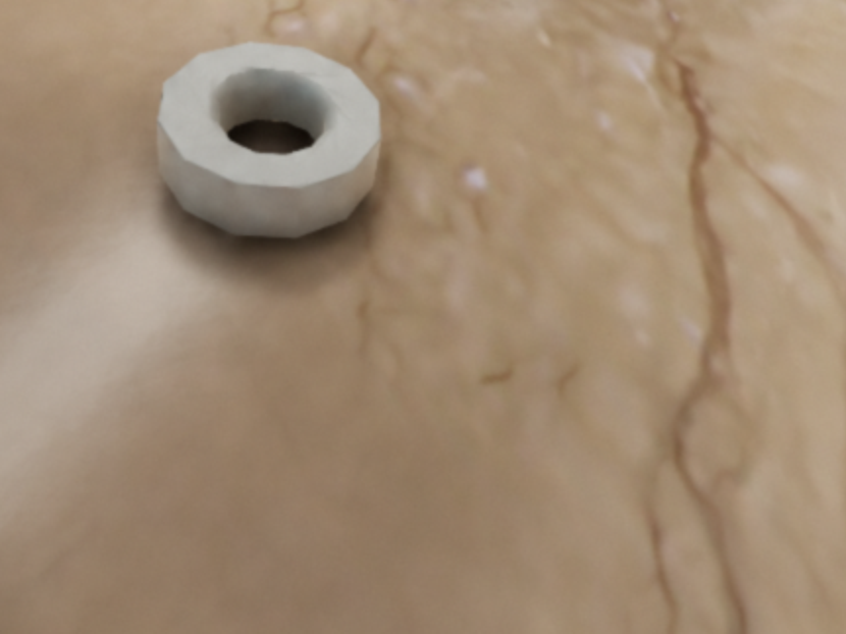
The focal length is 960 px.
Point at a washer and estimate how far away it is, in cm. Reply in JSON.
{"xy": [313, 179], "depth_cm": 12.6}
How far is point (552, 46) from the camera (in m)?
0.177
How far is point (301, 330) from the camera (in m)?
0.122
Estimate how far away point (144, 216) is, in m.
0.129
